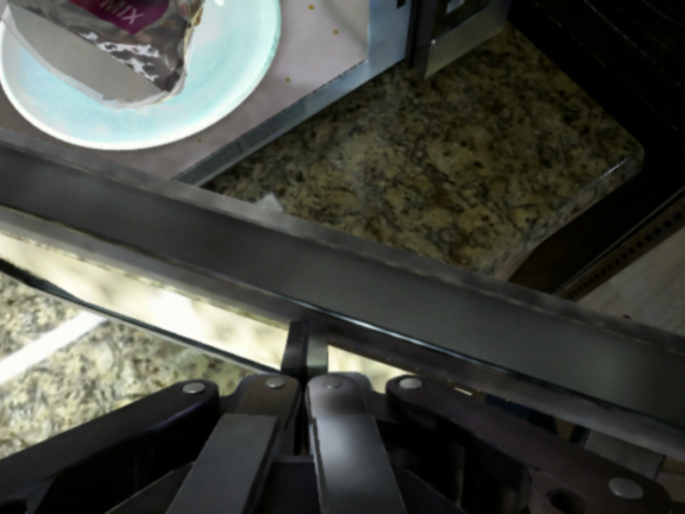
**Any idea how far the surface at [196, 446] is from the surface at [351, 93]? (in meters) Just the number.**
0.45

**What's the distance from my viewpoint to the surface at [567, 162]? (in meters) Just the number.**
0.50

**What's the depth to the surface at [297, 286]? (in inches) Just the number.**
6

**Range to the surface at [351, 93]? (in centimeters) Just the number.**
51

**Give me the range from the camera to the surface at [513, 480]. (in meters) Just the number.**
0.10

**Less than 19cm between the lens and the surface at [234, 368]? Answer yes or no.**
No.

